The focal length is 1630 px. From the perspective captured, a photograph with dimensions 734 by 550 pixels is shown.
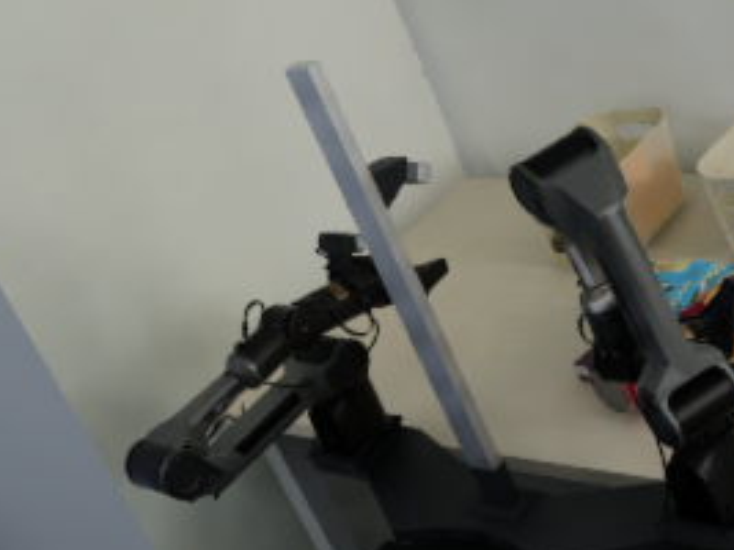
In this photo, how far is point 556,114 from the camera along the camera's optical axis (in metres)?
2.716

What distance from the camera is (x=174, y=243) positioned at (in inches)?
99.60

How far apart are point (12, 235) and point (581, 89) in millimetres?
940

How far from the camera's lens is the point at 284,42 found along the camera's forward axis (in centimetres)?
265.9

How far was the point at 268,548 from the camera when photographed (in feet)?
8.813

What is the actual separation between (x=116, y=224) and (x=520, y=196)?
91.6 centimetres

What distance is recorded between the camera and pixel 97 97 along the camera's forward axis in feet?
7.951

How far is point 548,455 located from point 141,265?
75.6 cm

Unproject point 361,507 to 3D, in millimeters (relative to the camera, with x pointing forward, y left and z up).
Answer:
(2825, 10, -405)

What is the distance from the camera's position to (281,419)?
2092 mm

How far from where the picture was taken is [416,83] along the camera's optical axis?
2864 millimetres

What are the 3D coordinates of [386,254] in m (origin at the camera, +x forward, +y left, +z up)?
(1.803, -0.021, 0.022)

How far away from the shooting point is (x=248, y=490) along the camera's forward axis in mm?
2653

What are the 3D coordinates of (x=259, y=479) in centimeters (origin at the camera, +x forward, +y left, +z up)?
(266.7, 17.6, -33.7)

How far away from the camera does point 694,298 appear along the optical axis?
6.784 feet
